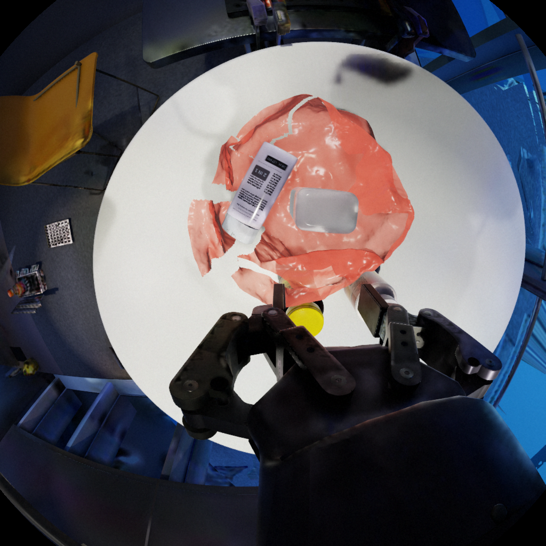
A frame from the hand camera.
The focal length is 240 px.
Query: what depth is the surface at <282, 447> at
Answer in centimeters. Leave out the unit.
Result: 5.3
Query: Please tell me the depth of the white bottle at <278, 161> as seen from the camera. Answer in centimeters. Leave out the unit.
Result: 24.3
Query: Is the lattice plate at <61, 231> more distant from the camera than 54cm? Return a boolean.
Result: True
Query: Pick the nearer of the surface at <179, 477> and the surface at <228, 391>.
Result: surface at <228, 391>
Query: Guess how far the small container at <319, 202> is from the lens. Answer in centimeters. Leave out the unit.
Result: 20.2
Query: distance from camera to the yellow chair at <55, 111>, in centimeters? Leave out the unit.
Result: 48.3
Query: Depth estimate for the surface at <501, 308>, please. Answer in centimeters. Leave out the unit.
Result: 36.0
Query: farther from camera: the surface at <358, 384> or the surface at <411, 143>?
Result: surface at <411, 143>
